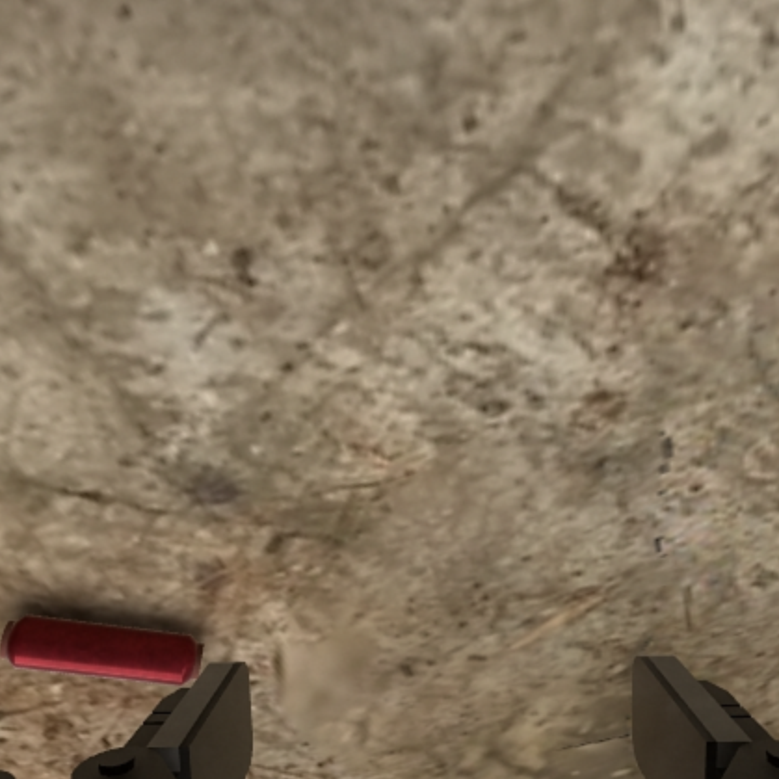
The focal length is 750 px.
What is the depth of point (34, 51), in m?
0.14
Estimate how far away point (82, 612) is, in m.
0.23
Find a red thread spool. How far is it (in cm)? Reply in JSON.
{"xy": [36, 653], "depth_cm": 21.4}
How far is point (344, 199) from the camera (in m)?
0.17
